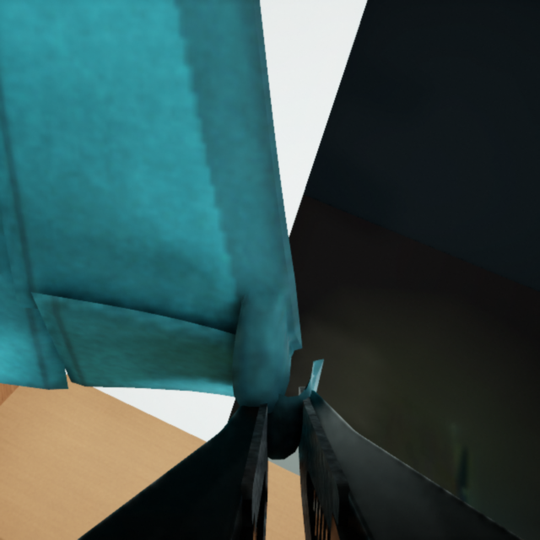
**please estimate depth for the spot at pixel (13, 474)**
Approximately 74.4 cm.

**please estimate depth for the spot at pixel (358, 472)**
Approximately 7.4 cm.

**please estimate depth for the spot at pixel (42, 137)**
Approximately 10.1 cm.

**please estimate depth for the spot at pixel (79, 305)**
Approximately 11.4 cm.

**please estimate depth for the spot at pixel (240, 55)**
Approximately 9.3 cm.

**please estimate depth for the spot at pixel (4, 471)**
Approximately 74.5 cm.

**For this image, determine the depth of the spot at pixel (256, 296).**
That's 11.1 cm.

